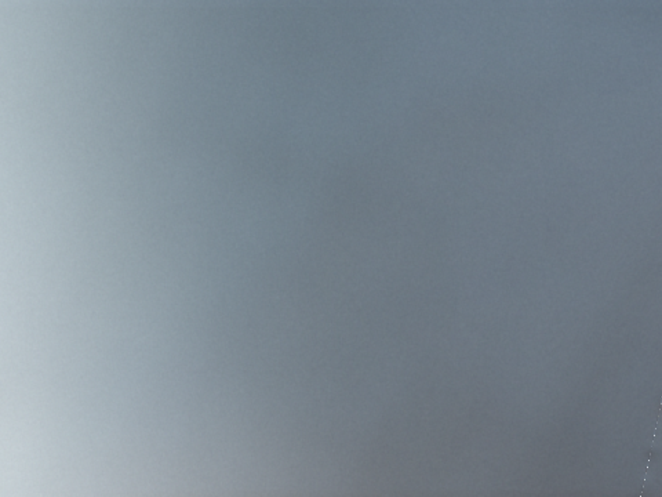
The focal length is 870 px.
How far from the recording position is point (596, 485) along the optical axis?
570 mm

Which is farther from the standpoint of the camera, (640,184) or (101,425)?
(101,425)

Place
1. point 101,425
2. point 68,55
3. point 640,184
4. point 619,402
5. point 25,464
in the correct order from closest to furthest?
point 640,184, point 619,402, point 68,55, point 101,425, point 25,464

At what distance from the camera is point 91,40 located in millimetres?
855

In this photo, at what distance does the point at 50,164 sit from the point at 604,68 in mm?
653

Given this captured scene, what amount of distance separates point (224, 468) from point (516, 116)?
48.6 centimetres

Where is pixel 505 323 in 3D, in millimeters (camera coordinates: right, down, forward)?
(119, 51, 592)

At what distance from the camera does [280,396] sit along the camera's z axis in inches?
30.54

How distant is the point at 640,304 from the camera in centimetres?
52.0

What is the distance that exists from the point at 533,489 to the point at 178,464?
0.44 metres

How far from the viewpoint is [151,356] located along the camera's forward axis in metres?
0.91

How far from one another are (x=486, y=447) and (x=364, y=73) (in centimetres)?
28.5

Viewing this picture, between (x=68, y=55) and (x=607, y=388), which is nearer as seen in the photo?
(x=607, y=388)

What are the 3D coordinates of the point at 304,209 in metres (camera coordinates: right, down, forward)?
(-0.022, -0.032, 0.703)

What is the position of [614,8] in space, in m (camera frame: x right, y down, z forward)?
(0.162, -0.137, 0.492)

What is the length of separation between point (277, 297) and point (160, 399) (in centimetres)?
24.0

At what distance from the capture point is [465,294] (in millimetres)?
610

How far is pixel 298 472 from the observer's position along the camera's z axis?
0.78m

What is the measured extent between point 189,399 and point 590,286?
1.542 feet

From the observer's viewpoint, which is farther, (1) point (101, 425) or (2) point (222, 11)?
(1) point (101, 425)

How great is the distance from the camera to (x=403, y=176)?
62.5 centimetres

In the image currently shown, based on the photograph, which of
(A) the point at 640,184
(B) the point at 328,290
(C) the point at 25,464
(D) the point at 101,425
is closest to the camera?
(A) the point at 640,184

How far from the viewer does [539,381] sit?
22.93 inches
